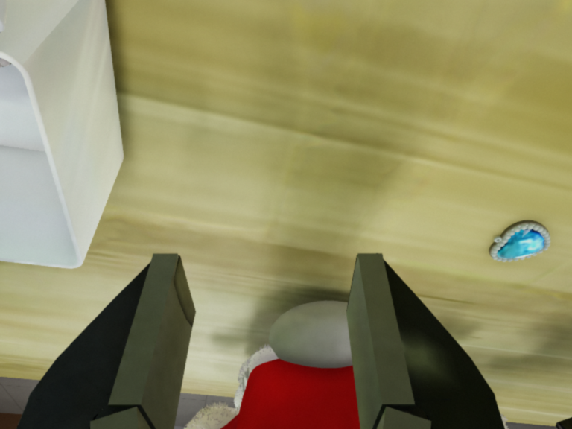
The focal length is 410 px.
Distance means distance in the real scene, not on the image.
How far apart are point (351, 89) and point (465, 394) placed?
0.124m

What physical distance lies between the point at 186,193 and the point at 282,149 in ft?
0.189

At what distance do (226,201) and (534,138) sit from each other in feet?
0.489

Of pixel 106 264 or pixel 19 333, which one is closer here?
pixel 106 264

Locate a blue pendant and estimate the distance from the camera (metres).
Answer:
(523, 232), 0.226 metres

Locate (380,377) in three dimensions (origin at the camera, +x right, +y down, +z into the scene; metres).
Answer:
(0.018, 0.031, 0.079)

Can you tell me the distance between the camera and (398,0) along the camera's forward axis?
5.62 inches

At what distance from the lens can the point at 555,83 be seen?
6.51 inches

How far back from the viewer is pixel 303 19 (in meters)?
0.148

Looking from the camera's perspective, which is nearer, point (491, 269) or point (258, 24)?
point (258, 24)

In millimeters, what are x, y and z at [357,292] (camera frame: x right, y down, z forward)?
(18, 19, 102)

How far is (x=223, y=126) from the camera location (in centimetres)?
18.2

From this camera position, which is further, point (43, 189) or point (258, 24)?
point (43, 189)

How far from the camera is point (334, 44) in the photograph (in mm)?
154

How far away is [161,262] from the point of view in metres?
0.099

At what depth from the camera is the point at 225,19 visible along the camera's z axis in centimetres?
14.8

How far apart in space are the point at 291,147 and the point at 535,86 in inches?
4.06

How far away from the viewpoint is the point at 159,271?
9.7 centimetres
